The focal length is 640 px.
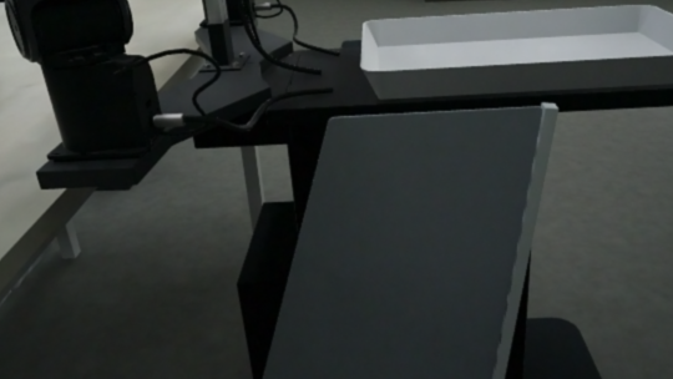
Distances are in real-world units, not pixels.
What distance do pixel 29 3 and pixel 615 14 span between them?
0.843 m

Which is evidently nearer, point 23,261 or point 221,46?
point 23,261

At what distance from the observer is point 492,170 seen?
0.760 meters

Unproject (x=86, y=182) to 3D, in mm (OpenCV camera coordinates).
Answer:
(-235, -7, 611)

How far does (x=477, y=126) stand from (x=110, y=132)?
40.0cm

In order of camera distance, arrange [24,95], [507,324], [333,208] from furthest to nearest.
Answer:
[24,95]
[507,324]
[333,208]

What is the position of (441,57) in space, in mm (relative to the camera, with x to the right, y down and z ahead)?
(157, -195, 936)

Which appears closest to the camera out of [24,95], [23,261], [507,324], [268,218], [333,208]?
[23,261]

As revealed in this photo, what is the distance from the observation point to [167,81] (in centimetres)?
100.1

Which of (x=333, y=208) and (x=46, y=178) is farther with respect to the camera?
(x=333, y=208)

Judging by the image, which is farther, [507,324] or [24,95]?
[24,95]

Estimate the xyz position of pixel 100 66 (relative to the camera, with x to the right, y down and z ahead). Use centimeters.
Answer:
(-21.6, -11.3, 59.0)

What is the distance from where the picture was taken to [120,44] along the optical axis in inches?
23.93

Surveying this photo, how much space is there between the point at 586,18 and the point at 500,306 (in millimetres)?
489

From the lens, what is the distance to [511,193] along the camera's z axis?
77.3 cm

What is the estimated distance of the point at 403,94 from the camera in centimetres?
78.5

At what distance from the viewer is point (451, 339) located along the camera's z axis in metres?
0.877

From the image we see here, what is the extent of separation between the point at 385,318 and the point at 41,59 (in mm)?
527

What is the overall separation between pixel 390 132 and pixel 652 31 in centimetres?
49.8

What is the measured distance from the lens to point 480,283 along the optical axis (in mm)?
833

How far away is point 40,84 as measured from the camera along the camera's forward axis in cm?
102.1

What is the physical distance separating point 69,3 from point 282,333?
1.666 ft

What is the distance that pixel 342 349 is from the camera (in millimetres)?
893
